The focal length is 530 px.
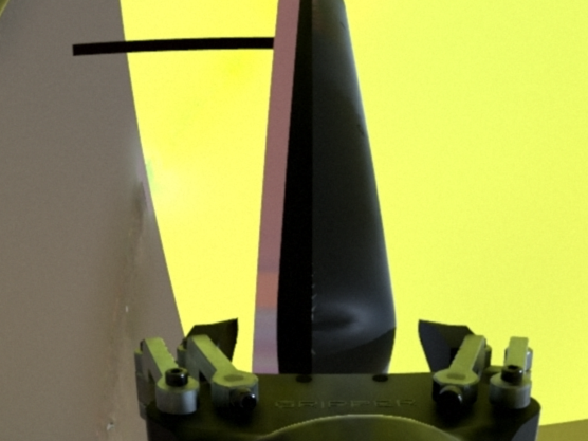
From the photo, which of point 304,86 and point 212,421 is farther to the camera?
point 304,86

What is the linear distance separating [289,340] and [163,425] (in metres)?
0.067

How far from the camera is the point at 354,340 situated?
18.0cm

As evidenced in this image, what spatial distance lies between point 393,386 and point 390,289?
0.083 m

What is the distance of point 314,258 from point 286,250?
0.012m

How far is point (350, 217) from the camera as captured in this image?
0.695ft

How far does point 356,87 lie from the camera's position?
33.5cm

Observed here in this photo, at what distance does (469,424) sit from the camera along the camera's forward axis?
0.106 meters

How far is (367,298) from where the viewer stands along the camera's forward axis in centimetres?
18.6

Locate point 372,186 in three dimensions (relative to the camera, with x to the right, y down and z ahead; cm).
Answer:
(3.8, -1.6, 25.4)

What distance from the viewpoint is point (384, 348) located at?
0.195 metres

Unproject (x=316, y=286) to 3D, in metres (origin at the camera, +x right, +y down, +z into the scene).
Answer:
(0.008, 0.022, 0.177)

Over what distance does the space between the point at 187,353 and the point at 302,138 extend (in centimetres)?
12.5

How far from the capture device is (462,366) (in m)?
0.125

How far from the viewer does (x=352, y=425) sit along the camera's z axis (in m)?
0.084
